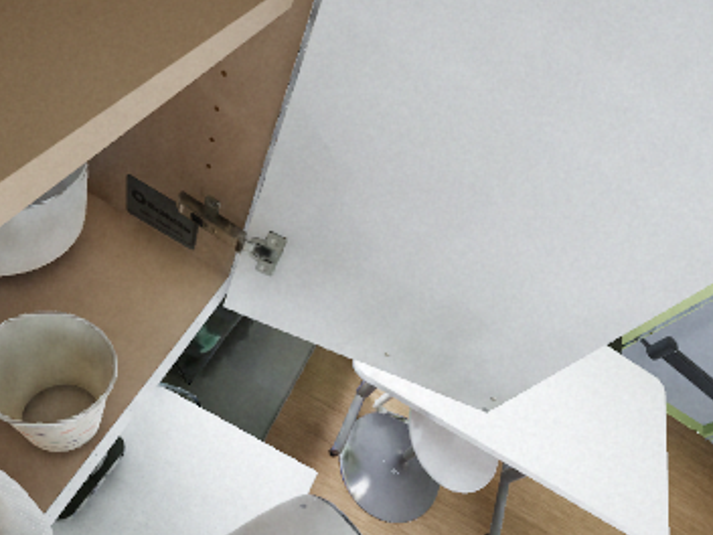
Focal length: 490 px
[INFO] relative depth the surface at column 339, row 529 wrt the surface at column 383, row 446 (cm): -173.6
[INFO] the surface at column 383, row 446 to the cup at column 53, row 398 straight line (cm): 183.1
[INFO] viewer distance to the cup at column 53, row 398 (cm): 41.5
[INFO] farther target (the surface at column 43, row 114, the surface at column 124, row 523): surface at column 124, row 523
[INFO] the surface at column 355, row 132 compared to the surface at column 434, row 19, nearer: surface at column 434, row 19
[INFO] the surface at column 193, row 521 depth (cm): 86.3
